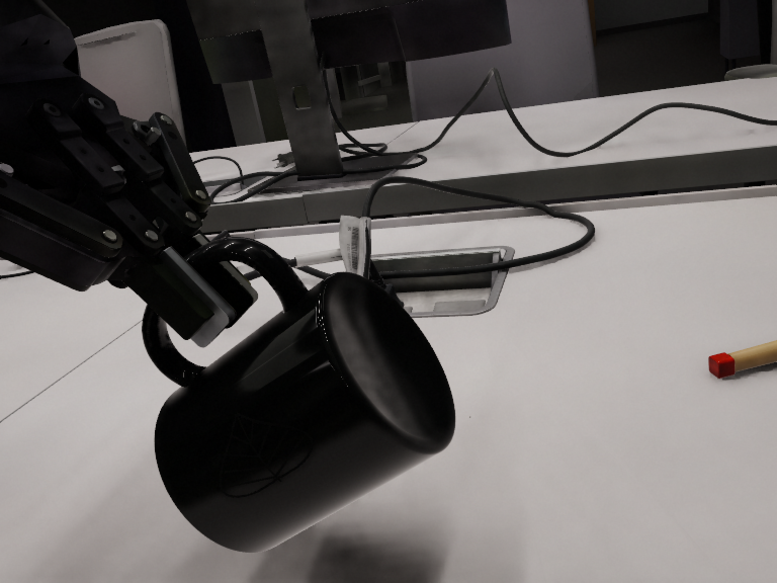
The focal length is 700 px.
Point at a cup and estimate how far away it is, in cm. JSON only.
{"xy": [313, 406], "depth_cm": 24.4}
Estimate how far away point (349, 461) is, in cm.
25.0
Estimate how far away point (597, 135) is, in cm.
109.3
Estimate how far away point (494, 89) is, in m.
1.847
